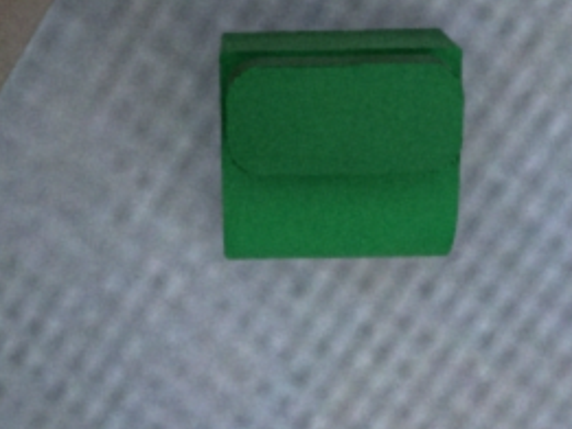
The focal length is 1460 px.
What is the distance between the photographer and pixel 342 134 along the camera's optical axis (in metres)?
0.36

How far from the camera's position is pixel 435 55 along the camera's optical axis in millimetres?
376

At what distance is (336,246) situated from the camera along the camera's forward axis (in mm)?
395

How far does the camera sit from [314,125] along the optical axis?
363mm

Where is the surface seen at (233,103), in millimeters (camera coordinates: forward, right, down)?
(361, -13, -27)

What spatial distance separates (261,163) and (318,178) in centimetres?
2.3

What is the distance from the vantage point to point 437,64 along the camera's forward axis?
14.18 inches

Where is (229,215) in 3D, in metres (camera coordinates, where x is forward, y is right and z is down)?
(0.386, -0.015, 0.000)

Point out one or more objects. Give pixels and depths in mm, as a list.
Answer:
- green block (321, 119): 362 mm

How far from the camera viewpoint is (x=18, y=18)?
305 mm

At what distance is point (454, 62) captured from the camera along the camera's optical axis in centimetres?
37.6

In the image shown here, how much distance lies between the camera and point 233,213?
385 mm

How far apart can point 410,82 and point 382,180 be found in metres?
0.03
